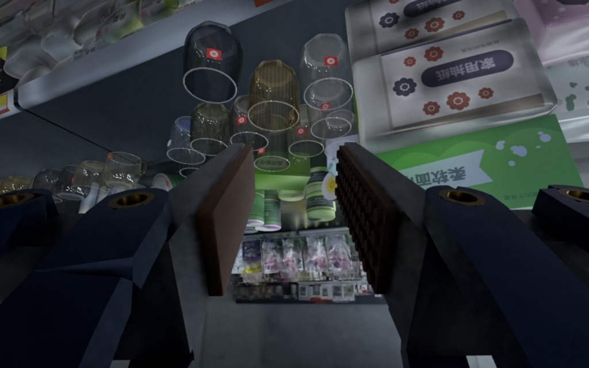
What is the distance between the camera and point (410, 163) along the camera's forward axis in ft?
0.961

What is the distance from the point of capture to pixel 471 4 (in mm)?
300

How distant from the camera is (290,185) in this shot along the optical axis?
0.887 m

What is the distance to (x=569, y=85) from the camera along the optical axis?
293 mm

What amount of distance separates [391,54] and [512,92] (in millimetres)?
124

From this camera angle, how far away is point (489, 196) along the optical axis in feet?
0.133

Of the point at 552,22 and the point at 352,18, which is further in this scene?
the point at 352,18

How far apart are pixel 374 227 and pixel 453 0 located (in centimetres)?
37.2

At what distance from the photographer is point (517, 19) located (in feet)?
0.885

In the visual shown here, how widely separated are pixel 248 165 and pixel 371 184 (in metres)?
0.043

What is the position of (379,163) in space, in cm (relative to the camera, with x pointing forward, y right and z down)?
(7.3, 2.3, -0.5)

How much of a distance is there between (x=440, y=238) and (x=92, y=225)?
1.68 inches

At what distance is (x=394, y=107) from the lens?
0.937 feet

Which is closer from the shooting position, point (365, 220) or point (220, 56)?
point (365, 220)

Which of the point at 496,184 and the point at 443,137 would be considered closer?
the point at 496,184

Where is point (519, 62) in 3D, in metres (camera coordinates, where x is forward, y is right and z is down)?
(0.256, 0.212, -0.115)

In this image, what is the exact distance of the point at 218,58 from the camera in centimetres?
36.4
